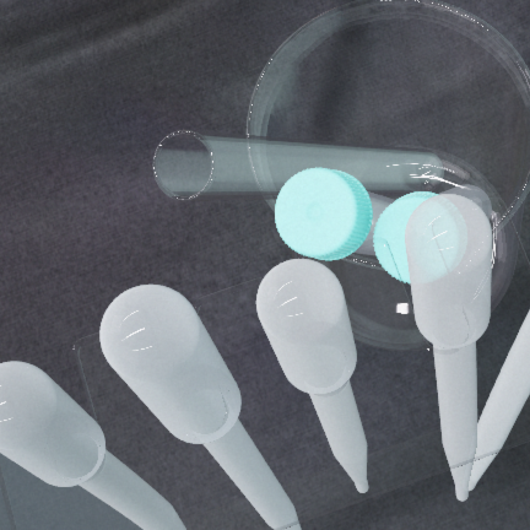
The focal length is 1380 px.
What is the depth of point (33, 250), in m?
0.450
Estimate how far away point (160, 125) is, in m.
0.464
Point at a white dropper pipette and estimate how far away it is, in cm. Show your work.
Pixel: (433, 239)
Edges: (408, 271), (491, 271)
Apparent size = 491 - 408 = 83 px
True size: about 1.3 cm
Depth = focal length * true size / apparent size = 1380 * 1.3 / 83 = 21.6 cm
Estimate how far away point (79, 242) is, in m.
0.451
